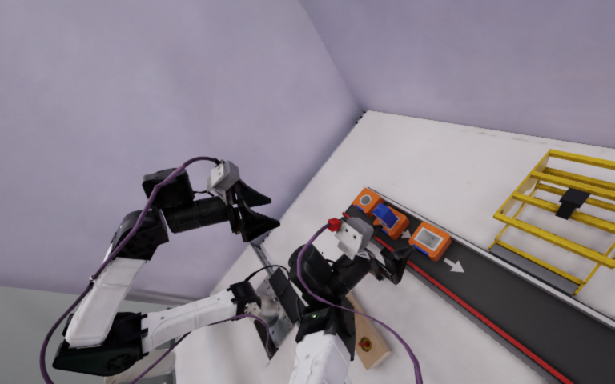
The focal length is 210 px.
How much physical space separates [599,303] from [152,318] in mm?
817

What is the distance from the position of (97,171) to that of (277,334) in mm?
649

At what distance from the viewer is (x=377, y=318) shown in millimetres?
504

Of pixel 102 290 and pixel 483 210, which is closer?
pixel 102 290

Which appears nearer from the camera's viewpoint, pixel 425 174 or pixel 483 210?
pixel 483 210

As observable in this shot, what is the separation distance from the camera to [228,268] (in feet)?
2.916

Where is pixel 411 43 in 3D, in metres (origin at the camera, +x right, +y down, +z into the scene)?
(0.245, -0.351, 0.505)

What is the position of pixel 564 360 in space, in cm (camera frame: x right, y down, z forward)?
(37.6, 24.7, 31.3)

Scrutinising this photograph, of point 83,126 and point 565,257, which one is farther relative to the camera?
point 83,126

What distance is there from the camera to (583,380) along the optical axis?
297 millimetres

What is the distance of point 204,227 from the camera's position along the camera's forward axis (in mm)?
758

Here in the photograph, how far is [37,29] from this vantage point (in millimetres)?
410

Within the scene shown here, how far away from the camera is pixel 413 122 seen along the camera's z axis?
2.353 ft

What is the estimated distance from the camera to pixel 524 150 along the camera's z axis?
494mm

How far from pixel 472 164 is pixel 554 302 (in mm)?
321

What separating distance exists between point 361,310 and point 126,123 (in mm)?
741

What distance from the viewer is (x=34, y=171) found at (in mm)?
483
